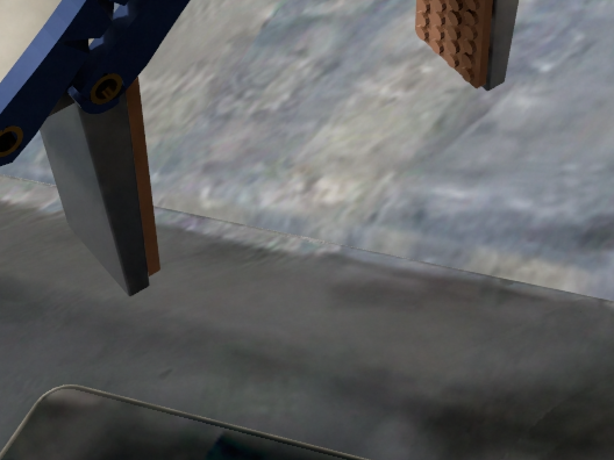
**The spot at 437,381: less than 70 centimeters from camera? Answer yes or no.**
Yes.

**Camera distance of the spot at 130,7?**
31.4 centimeters.

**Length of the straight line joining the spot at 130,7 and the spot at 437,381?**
18.8 centimeters.

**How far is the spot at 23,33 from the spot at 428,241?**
27.1 centimeters.

